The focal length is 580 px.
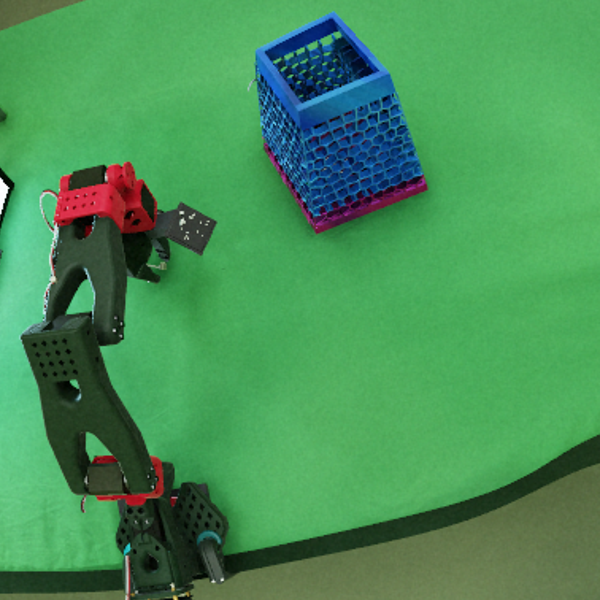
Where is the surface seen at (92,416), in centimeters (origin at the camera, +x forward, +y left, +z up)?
(37.9, 14.4, -8.2)

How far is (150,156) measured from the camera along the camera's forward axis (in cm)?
67.5

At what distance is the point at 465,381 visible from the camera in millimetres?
550

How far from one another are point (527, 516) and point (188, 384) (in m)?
0.95

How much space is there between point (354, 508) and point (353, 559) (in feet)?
2.51

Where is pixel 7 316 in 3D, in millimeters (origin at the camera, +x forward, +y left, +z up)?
(618, 343, -24)

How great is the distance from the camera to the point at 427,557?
1161 mm

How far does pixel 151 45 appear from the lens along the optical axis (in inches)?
29.30

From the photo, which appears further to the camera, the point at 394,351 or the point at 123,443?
the point at 394,351

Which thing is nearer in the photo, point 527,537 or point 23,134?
point 23,134

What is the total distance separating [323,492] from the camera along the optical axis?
1.718 ft

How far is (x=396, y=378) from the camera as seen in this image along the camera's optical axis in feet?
1.83

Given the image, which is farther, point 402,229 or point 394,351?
point 402,229

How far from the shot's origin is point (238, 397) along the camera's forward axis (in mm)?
566

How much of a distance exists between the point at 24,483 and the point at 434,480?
420mm

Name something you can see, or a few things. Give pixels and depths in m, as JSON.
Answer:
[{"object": "blue mesh basket", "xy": [310, 132], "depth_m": 0.503}]

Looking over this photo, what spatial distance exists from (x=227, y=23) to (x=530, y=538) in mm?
1188

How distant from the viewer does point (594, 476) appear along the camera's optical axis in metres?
1.18
